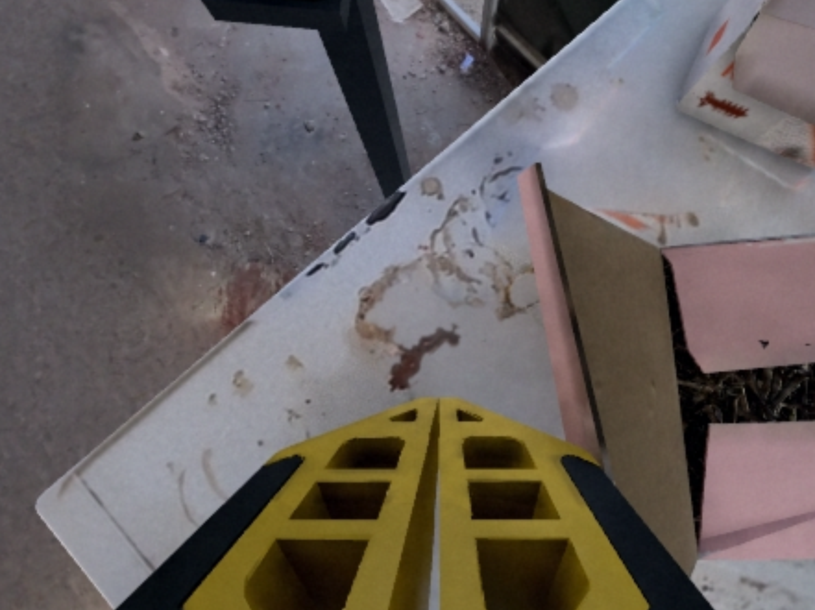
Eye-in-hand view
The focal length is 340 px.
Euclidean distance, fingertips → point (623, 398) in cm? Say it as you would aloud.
six centimetres
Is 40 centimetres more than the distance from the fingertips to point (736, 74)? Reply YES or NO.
YES
